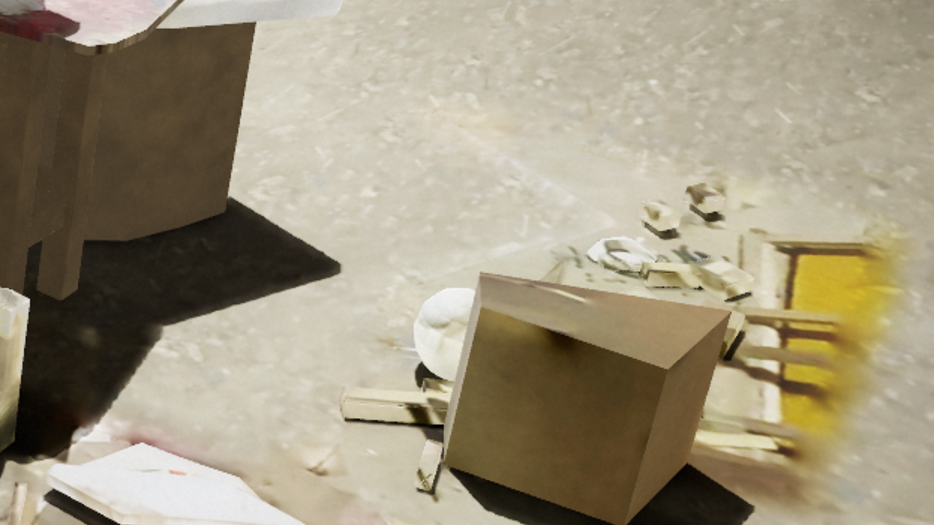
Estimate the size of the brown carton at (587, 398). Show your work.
Physical span ≈ 30.9 cm
Edges: (457, 368), (698, 424)
Span in the image = sqrt((698 - 457)^2 + (424 - 368)^2) = 247 px
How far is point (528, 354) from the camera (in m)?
2.207
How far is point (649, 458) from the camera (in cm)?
221.9
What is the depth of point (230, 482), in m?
2.182
